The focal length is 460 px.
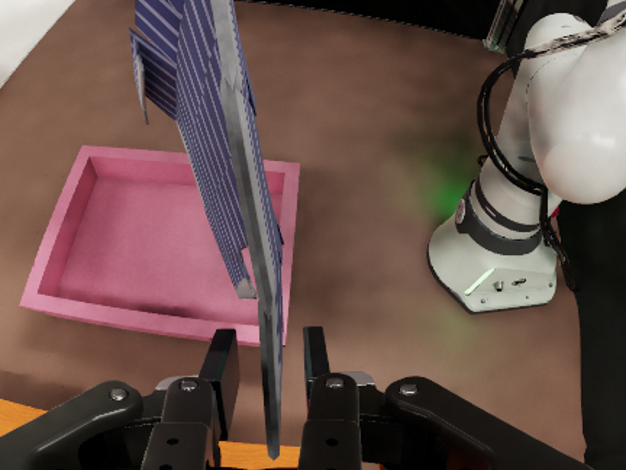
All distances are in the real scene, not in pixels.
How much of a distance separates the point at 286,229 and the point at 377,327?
0.189 metres

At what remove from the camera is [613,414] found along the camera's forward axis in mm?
514

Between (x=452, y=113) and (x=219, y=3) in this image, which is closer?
(x=219, y=3)

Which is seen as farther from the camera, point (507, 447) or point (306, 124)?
point (306, 124)

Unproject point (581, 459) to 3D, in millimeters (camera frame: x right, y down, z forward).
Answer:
(395, 337, 553)

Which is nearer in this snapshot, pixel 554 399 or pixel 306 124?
pixel 554 399

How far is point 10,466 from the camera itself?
0.242 ft

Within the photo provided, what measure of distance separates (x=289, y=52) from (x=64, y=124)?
50.0 cm

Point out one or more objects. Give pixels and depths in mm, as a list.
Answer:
- striped garment (216, 137): 356 mm

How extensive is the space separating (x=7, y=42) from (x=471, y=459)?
1283 millimetres

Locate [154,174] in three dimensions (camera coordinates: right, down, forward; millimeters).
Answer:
(-258, -96, 718)

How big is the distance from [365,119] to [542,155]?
1.711ft

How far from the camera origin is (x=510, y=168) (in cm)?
47.4

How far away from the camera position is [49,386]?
54.5 centimetres

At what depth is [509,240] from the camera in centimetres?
55.7

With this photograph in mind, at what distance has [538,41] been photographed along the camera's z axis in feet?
1.423

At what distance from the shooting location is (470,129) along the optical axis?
0.883 metres

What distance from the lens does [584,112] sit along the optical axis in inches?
13.40
